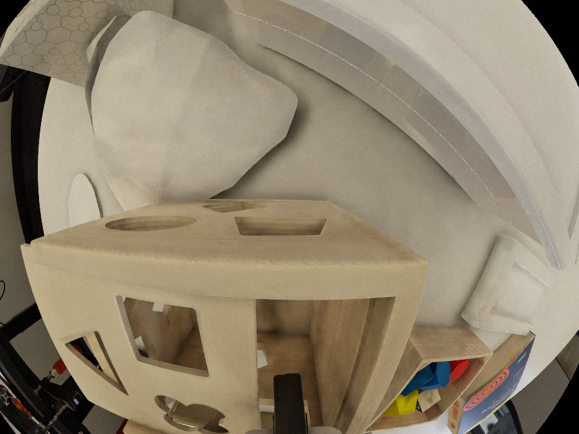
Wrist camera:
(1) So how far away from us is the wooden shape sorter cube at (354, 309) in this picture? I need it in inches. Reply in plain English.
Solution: The wooden shape sorter cube at (354, 309) sits 3.3 in from the camera.
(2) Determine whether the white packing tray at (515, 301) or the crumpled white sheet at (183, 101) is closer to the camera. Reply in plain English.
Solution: Of the white packing tray at (515, 301) and the crumpled white sheet at (183, 101), the one in front from the camera's view is the crumpled white sheet.
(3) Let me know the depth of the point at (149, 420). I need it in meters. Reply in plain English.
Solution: The camera is separated from the point at (149, 420) by 0.080 m.
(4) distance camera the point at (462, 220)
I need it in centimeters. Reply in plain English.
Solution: The point at (462, 220) appears at a camera distance of 19.6 cm.
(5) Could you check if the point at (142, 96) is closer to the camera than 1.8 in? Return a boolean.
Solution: false
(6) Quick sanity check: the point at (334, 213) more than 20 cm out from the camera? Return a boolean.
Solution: false
